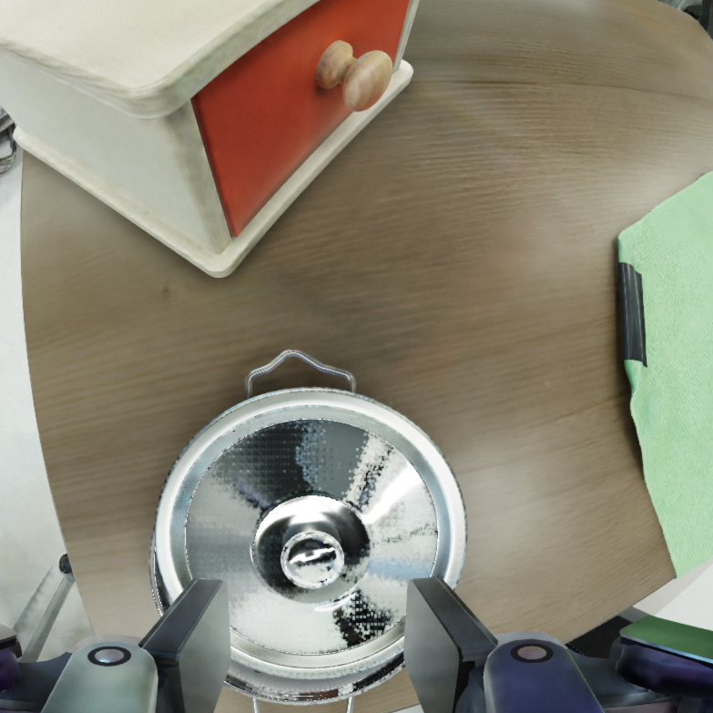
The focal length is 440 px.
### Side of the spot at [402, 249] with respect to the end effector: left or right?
right

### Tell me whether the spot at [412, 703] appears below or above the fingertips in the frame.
below

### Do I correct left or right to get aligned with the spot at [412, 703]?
right

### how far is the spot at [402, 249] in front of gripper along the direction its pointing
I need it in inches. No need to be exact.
about 3in

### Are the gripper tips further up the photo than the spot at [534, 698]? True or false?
true

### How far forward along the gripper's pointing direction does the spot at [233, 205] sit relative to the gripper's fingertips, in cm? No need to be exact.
about 4cm

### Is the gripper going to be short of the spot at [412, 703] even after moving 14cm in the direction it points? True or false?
false

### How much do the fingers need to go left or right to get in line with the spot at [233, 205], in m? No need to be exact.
0.03m left

